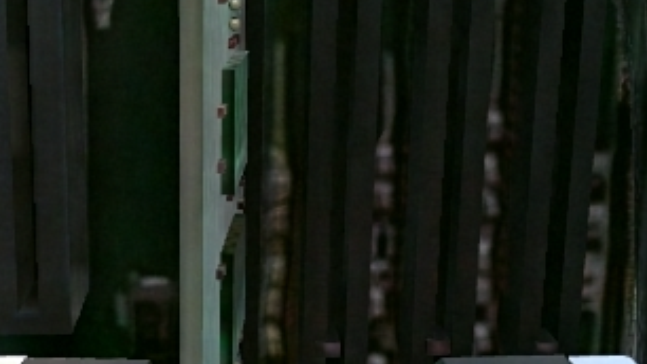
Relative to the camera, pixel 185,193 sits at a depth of sixty-two millimetres.
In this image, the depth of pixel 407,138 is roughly ninety-seven millimetres.
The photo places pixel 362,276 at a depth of ninety-four millimetres.
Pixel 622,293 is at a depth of one hundred four millimetres.
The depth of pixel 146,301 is ninety-nine millimetres.
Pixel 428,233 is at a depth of ninety-four millimetres.
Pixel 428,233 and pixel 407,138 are ten millimetres apart.
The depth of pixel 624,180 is one hundred one millimetres.
